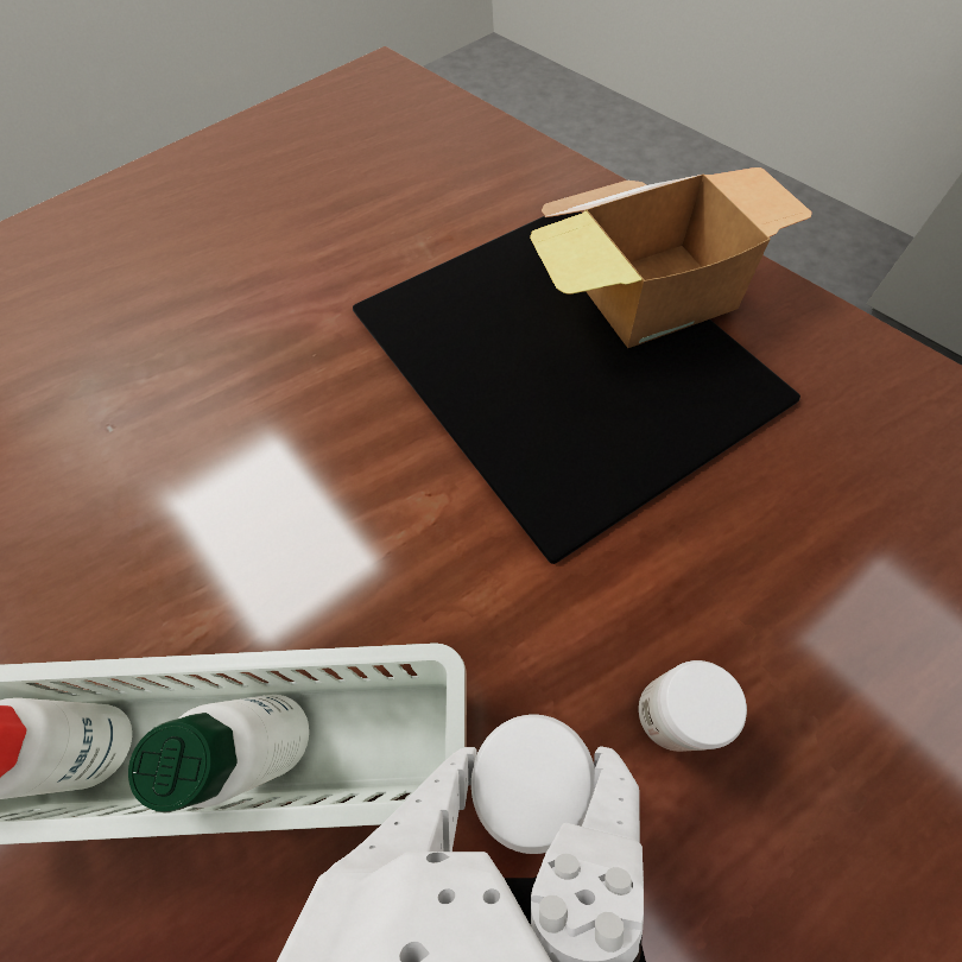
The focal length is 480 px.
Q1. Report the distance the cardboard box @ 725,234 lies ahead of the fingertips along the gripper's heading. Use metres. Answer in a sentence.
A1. The remaining forward travel before the fingers are even with the cardboard box @ 725,234 is 0.27 m.

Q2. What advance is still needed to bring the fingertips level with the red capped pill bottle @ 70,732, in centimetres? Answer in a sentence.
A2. Along the tool axis, the red capped pill bottle @ 70,732 sits beyond the tool tip by 6 cm.

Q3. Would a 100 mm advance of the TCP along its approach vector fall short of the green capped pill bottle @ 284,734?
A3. no

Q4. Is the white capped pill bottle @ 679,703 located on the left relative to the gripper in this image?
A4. no

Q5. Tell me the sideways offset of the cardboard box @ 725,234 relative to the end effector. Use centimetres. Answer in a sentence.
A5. The left/right gap between the gripper fingers and the cardboard box @ 725,234 measures 16 cm right.

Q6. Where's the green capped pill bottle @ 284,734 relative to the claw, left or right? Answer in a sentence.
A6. The green capped pill bottle @ 284,734 lies to the gripper's left.

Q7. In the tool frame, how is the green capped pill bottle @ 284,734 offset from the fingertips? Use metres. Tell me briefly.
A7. Go 0.12 m left, 0.04 m down and 0.07 m forward.

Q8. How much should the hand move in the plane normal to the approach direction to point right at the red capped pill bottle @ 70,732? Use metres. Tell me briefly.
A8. You'd move 0.22 m left and 0.03 m down.

